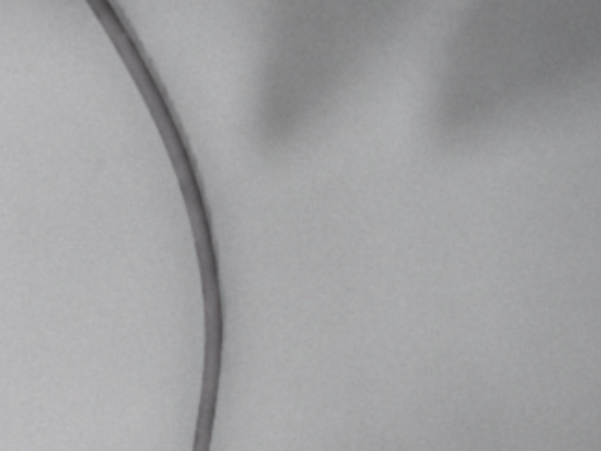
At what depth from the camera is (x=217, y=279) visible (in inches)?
6.19

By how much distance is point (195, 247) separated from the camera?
0.510 ft

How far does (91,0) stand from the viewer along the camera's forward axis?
14.5cm

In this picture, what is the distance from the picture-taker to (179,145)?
151mm

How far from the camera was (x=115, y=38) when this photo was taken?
14.7cm
